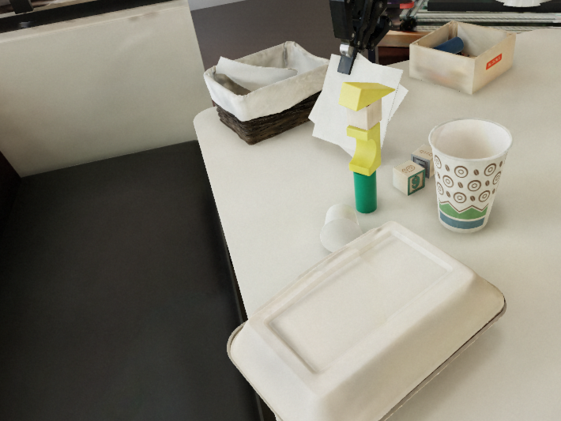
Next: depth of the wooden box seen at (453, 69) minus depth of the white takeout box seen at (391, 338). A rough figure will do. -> 45cm
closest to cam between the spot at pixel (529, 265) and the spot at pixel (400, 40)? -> the spot at pixel (529, 265)
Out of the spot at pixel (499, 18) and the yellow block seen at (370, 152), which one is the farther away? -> the spot at pixel (499, 18)
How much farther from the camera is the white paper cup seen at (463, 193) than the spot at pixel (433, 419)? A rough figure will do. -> 12cm
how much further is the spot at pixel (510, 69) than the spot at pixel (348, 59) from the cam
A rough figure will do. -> 19cm
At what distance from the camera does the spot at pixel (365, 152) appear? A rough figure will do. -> 62cm
